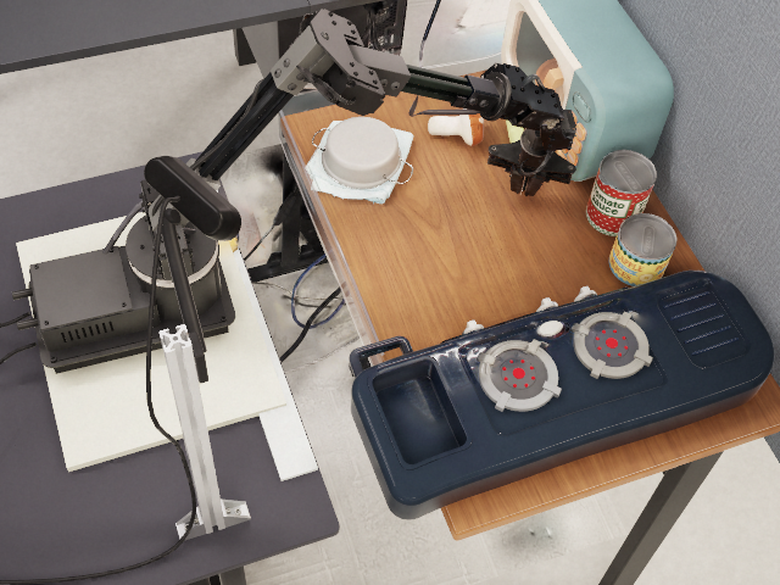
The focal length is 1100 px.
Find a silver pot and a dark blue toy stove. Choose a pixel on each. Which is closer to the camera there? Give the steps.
Silver pot: pixel (372, 157), depth ≈ 131.4 cm
Dark blue toy stove: pixel (468, 433), depth ≈ 110.5 cm
Depths: 110.5 < 131.4
Closer: dark blue toy stove
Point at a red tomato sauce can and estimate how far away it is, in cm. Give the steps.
Pixel: (605, 207)
Edge pixels: (606, 235), (634, 151)
Size in pixels = sqrt((634 - 606)^2 + (235 - 151)^2) = 89 px
Actual size ≈ 10.4 cm
Depth = focal length * actual size / size in pixels = 1100 * 10.4 / 89 = 128.5 cm
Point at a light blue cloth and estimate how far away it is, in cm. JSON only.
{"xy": [315, 168], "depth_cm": 134.4}
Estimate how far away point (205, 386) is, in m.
1.17
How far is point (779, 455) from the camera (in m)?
1.26
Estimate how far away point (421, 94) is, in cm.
107.0
